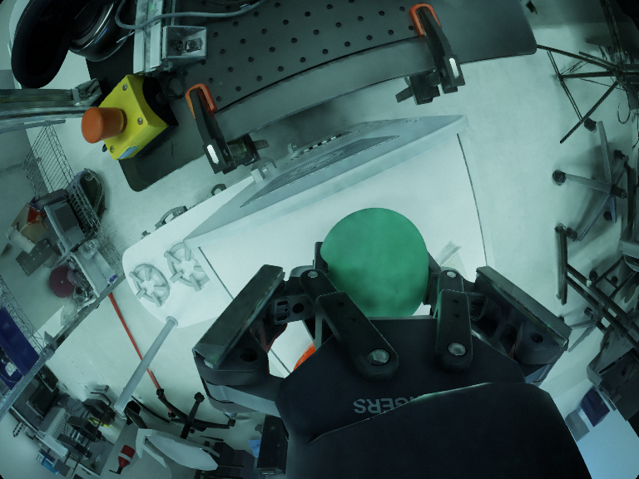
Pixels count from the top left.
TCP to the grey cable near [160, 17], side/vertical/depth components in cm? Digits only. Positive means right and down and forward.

(-19.7, -21.5, 10.0)

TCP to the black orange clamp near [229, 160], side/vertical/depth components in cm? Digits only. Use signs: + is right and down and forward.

(-12.9, -4.5, 12.5)

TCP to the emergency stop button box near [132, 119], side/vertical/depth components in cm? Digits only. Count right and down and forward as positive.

(-23.2, -10.5, 10.0)

